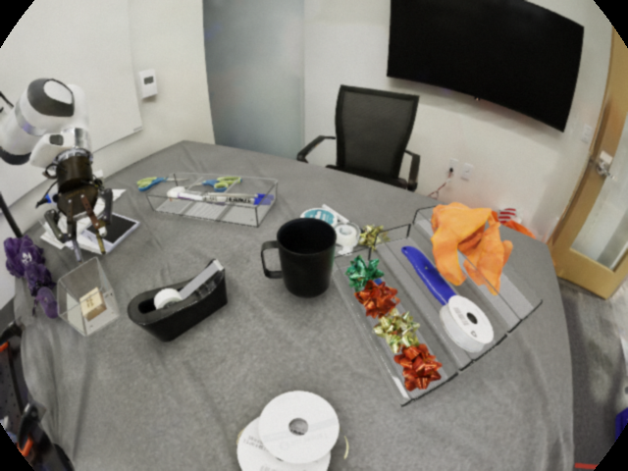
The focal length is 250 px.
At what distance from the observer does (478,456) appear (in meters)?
0.176

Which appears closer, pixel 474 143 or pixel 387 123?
pixel 387 123

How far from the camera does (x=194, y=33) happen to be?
84.1 centimetres

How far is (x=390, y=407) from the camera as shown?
0.251 m

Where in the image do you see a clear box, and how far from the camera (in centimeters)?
(83,278), 31.8 centimeters

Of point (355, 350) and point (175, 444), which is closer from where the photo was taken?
point (175, 444)

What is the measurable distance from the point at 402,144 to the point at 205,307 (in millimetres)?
1224

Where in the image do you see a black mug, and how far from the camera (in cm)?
[299,273], 33.7 cm

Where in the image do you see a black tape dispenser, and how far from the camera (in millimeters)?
[210, 295], 333 millimeters

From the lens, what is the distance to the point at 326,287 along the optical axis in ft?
1.241

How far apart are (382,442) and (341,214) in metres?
0.458

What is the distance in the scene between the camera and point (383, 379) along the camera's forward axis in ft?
0.929

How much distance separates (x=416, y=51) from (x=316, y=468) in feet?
5.941

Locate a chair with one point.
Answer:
[378, 137]

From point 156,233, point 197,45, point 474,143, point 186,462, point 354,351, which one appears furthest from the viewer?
point 474,143

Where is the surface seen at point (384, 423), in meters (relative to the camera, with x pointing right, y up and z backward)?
(0.084, -0.225, -0.235)

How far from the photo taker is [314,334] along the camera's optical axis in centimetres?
33.8

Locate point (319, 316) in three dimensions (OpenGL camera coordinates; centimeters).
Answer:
(0.8, -12.1, -36.4)

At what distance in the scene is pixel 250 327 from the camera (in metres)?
0.344

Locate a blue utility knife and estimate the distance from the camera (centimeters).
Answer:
(438, 283), 34.1 centimeters

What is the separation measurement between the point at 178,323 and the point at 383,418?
0.299 metres

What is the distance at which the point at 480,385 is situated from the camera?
25.5 centimetres

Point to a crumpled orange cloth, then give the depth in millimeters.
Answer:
[460,232], 323 millimeters
